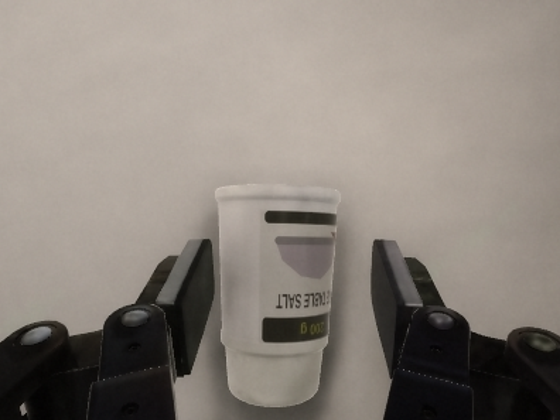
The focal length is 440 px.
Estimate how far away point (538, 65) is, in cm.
19.2
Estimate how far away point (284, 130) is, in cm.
18.5
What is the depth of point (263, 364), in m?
0.137
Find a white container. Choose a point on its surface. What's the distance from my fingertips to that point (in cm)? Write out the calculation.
Where the fingertips would meet: at (290, 265), depth ≈ 14.3 cm
White container: at (266, 284), depth ≈ 13.6 cm
Forward = object depth − fingertip depth = 13.6 − 14.3 = -0.7 cm
Right of the fingertips ≈ -0.7 cm
Down from the fingertips ≈ 0.5 cm
Distance = √(forward² + right² + down²) = √((-0.7)² + (-0.7)² + 0.5²) = 1.1 cm
